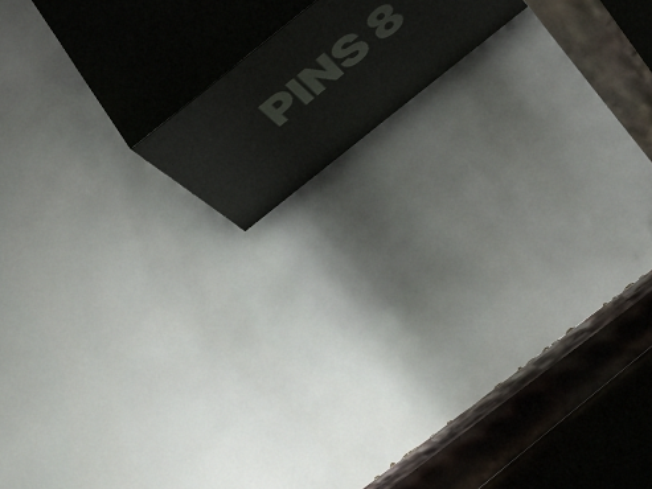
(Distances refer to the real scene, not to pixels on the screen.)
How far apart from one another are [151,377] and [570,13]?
0.727 ft

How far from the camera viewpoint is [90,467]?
692mm

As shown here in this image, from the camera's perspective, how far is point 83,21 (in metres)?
0.645

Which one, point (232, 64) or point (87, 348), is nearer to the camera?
point (232, 64)

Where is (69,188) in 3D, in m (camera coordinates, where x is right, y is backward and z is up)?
(-0.074, -0.720, 0.016)

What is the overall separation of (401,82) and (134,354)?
107 mm

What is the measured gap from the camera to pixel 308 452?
67.0 centimetres

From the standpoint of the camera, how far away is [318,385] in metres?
0.674

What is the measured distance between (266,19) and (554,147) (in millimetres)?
93

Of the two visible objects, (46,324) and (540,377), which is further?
(46,324)

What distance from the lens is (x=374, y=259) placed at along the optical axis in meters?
0.678

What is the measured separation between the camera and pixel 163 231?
705 millimetres

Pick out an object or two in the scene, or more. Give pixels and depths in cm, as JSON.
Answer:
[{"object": "black box", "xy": [262, 167], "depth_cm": 67.2}]

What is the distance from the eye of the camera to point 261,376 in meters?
0.681

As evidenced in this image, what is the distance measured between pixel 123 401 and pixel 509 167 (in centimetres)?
12.6

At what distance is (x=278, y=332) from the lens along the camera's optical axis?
0.683m

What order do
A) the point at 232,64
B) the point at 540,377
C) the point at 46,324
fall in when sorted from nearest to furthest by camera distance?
the point at 232,64 → the point at 540,377 → the point at 46,324

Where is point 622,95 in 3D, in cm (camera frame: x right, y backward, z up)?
(6.6, -55.8, 3.3)
